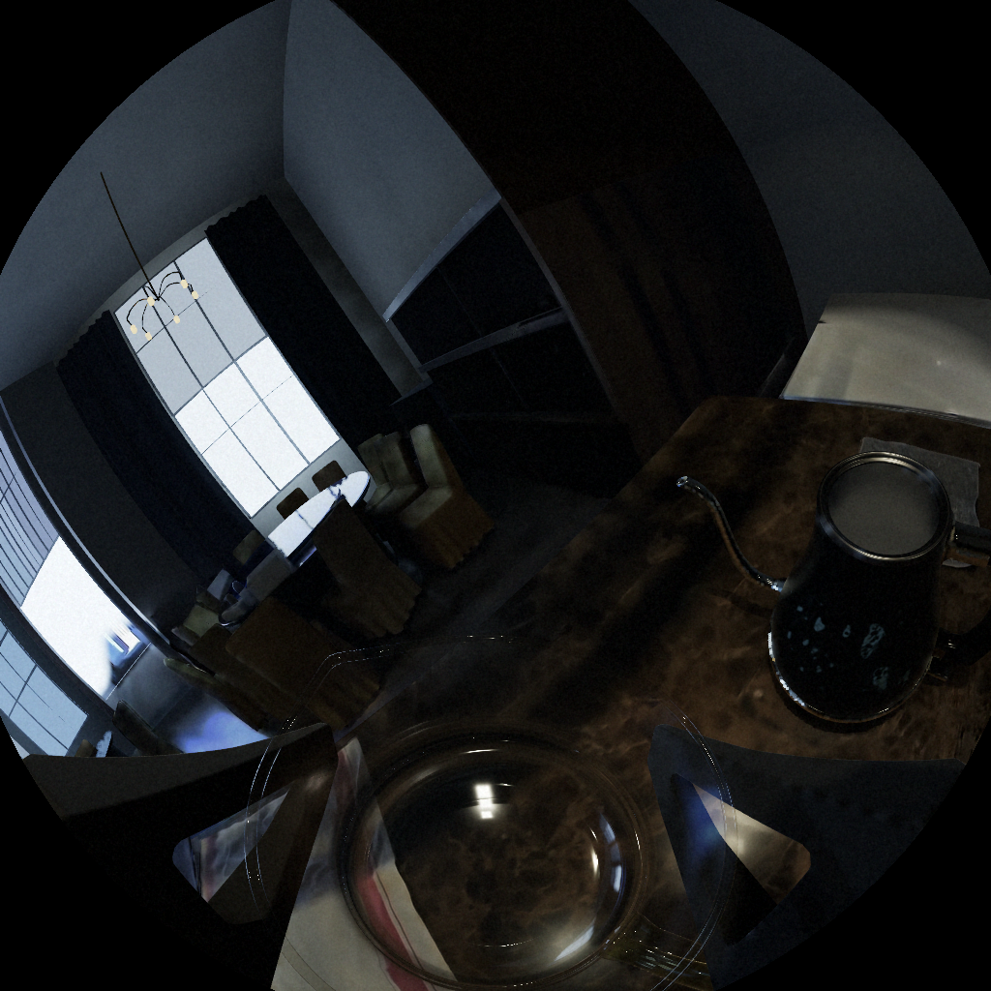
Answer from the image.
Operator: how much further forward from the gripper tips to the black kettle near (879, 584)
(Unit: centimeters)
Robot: 3.6 cm
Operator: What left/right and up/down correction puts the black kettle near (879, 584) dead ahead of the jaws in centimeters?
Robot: right 19.6 cm, up 2.0 cm
